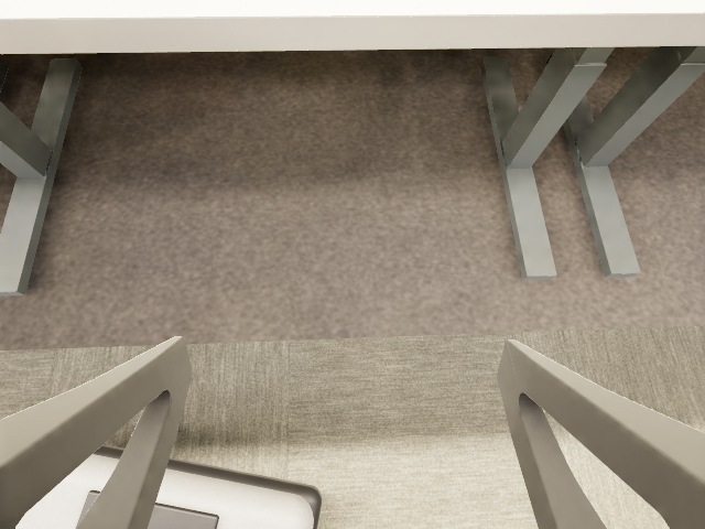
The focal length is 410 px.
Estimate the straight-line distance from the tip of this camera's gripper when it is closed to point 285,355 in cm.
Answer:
81.3

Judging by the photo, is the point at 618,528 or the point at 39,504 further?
the point at 618,528

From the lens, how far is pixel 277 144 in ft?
3.60

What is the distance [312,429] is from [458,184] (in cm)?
68.6

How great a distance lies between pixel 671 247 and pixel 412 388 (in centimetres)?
73.9

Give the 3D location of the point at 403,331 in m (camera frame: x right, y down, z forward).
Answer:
(0.115, 0.149, 0.928)

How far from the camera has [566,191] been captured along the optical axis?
1.07m

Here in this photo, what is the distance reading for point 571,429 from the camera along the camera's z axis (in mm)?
84

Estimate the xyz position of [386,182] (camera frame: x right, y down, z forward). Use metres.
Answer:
(0.086, -0.211, 1.065)

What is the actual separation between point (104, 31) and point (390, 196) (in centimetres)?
84.0

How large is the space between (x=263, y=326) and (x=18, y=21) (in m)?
0.74

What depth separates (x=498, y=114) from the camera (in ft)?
3.65

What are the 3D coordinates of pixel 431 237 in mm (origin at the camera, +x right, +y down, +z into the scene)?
(193, -66, 1013)

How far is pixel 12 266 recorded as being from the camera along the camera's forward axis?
0.92 metres

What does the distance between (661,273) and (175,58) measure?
4.620 ft

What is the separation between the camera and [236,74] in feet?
3.87

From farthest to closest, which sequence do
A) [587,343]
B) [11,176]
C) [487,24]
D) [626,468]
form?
[11,176] → [587,343] → [487,24] → [626,468]

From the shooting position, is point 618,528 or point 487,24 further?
point 618,528

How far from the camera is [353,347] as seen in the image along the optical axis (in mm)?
911

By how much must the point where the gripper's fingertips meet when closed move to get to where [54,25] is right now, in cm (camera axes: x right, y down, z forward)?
(-17.2, -16.6, 12.3)

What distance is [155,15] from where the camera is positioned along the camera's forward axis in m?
0.24

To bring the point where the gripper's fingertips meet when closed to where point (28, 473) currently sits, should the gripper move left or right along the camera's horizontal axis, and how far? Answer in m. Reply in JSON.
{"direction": "left", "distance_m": 0.046}

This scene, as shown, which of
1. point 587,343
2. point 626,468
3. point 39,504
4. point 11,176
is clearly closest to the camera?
point 626,468

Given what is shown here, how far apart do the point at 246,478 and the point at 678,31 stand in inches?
31.24

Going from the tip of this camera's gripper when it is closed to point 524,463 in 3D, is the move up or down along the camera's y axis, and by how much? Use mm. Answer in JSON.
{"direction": "down", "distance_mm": 24}

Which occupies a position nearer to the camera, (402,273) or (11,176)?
(402,273)

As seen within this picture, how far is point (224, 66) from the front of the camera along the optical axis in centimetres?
118.8
